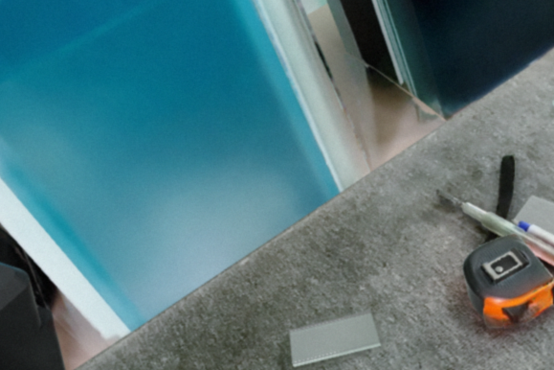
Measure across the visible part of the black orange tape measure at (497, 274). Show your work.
Real size ~ 7.0 cm
Opposite edges: (475, 249), (535, 318)
Size in the image = sqrt((535 - 475)**2 + (318 - 249)**2) = 91 px
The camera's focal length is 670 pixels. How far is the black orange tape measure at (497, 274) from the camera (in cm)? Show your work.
Distance from the camera = focal length * real size / size in the image = 670 * 7.0 / 91 = 51.5 cm
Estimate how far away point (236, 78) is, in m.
1.404
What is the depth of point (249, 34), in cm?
137.9
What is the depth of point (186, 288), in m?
1.555
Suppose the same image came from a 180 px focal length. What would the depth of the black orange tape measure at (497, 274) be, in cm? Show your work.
Distance from the camera = focal length * real size / size in the image = 180 * 7.0 / 91 = 13.8 cm
